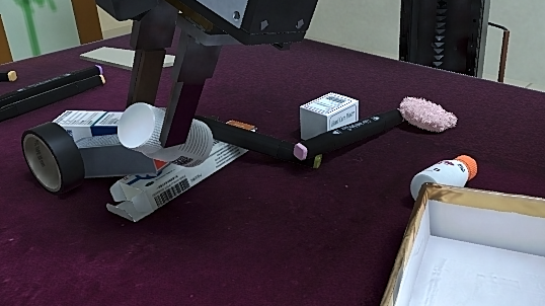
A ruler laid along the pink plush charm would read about 0.057 m.
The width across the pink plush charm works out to 0.027 m.
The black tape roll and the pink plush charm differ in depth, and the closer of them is the black tape roll.
